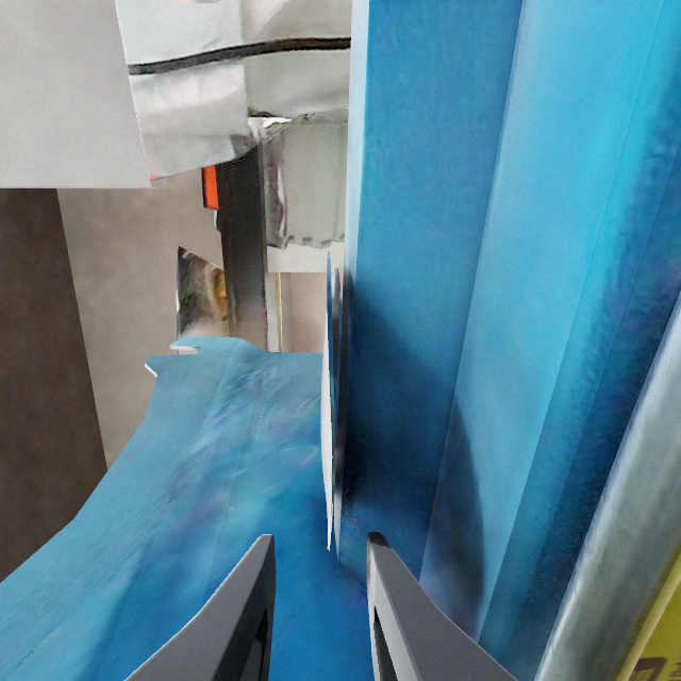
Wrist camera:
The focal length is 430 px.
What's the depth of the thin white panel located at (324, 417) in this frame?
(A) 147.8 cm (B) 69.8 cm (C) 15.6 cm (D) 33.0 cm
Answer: C
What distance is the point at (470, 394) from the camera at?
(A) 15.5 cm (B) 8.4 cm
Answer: B
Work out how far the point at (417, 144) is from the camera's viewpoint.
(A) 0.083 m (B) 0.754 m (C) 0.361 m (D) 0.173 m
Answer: A
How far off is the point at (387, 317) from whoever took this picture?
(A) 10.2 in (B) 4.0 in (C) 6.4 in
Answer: B
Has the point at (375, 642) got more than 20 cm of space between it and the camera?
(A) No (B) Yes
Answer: A
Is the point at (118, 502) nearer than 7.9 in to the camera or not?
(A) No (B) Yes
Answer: B
